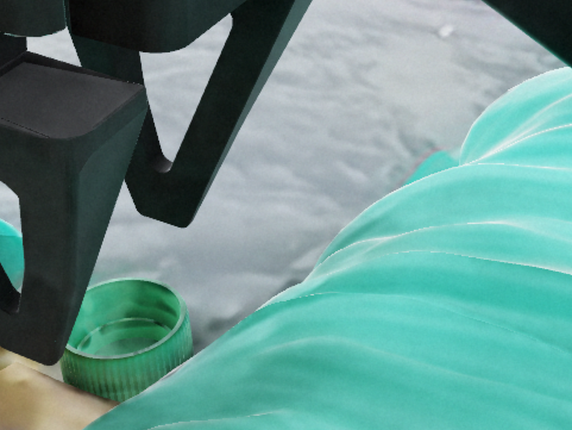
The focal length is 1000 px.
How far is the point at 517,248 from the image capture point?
0.567 feet

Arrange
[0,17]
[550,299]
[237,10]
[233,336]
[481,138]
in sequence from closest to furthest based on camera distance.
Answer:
[0,17] → [550,299] → [233,336] → [237,10] → [481,138]

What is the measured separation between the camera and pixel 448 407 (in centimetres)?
13.9

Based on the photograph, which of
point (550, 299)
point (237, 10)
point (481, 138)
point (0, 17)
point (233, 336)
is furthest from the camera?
point (481, 138)

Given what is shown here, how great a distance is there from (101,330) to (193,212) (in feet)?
0.120

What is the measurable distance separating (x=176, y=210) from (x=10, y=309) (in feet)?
0.189

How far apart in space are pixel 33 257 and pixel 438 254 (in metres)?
0.070

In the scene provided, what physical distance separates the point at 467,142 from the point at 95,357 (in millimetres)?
116

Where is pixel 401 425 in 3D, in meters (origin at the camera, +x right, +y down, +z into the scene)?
(0.016, 0.029, 0.138)

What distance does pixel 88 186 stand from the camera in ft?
0.499

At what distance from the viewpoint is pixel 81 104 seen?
148 millimetres

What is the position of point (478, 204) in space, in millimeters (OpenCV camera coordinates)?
(38, -2, 200)

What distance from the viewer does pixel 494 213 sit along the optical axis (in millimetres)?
197

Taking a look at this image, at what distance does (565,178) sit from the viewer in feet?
0.647

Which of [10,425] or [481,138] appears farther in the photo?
[481,138]

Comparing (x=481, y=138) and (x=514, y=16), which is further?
(x=481, y=138)

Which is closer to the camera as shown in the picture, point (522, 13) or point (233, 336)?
point (522, 13)

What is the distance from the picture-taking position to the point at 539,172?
19.9cm

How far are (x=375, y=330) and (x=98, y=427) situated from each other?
51mm

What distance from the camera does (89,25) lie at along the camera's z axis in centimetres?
16.1

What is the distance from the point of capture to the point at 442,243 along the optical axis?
0.179m

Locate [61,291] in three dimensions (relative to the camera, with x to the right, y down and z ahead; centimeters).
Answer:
(-4.1, 1.4, 18.1)

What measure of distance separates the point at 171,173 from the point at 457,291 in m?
0.097
